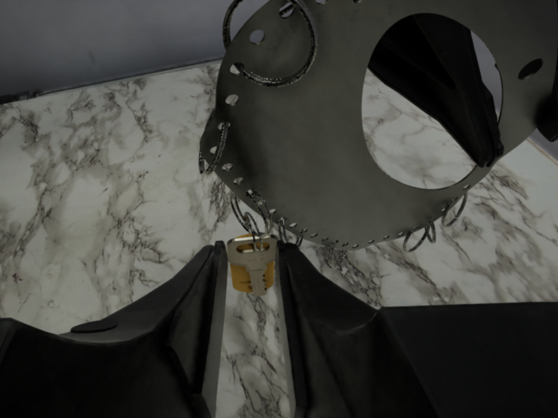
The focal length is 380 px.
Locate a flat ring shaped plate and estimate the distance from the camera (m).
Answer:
[312, 117], 0.123 m

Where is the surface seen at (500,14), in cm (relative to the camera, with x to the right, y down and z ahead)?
(6.4, -5.6, 11.4)

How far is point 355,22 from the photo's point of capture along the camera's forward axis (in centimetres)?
9.9

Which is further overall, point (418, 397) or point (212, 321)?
point (212, 321)

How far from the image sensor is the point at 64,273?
0.389 meters

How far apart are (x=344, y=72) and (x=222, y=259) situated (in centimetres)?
7.5

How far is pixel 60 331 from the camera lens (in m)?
0.347

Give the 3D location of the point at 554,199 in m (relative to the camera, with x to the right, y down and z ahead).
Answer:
(0.307, -0.011, 0.442)

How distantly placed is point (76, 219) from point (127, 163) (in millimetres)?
102

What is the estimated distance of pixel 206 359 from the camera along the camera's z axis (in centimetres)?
10.6

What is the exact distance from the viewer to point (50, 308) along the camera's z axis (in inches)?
14.28

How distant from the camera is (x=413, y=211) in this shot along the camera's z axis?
0.675 ft

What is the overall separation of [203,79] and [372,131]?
0.296 m

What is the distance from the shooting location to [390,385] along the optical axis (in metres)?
0.036

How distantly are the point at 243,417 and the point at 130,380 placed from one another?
274 mm

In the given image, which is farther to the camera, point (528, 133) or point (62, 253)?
point (62, 253)

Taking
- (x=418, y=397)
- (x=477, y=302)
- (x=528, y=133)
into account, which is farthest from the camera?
(x=477, y=302)

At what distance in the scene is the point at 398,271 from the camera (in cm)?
38.3
